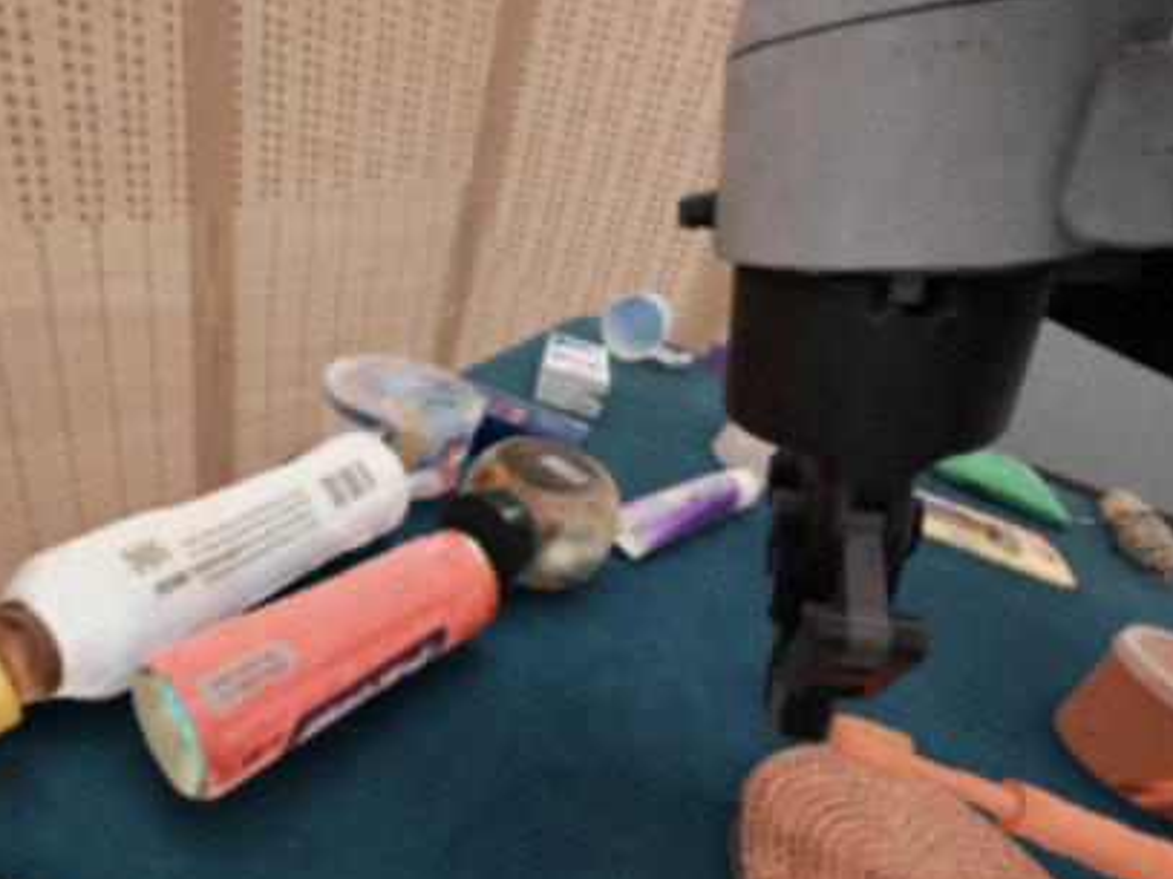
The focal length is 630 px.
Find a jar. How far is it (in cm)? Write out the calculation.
Location: (557, 497)
Edge pixels: (506, 441), (593, 573)
Size in pixels = √((593 - 506)² + (573 - 441)²) = 158 px
Real size ≈ 9.2 cm
Depth = focal length · real size / size in pixels = 630 · 9.2 / 158 = 36.7 cm
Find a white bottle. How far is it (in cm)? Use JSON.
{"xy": [122, 595], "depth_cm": 22.8}
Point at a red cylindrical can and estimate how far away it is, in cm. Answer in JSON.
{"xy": [301, 681], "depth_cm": 22.6}
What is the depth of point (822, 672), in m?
0.177
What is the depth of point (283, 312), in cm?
106.5
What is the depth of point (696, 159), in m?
1.114
